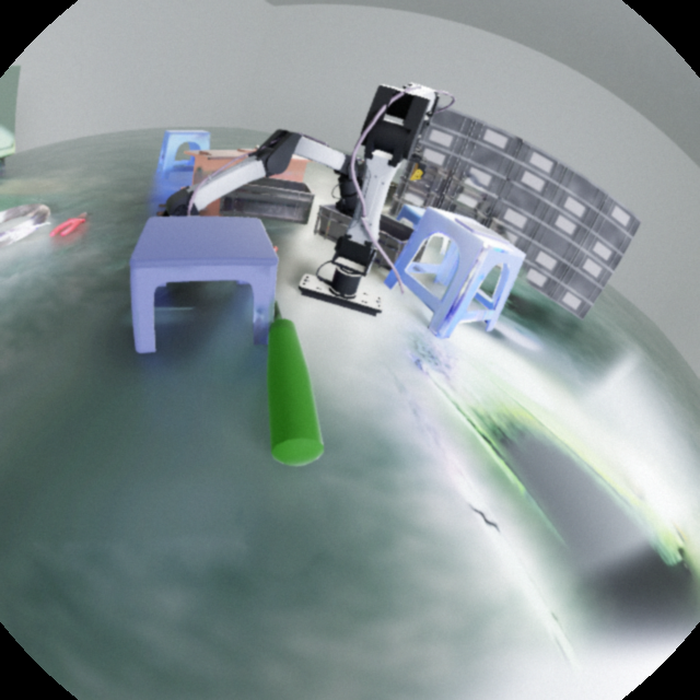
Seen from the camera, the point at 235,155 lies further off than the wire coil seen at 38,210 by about 16.5 inches.
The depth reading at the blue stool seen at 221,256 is 15.7 inches.
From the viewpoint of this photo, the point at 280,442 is 13.1 inches away.
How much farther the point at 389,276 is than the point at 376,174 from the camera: 13.6 inches.
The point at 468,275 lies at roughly 24.9 inches from the camera.
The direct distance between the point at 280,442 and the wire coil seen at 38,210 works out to 48.8 inches.
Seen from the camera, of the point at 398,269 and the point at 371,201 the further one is the point at 398,269.
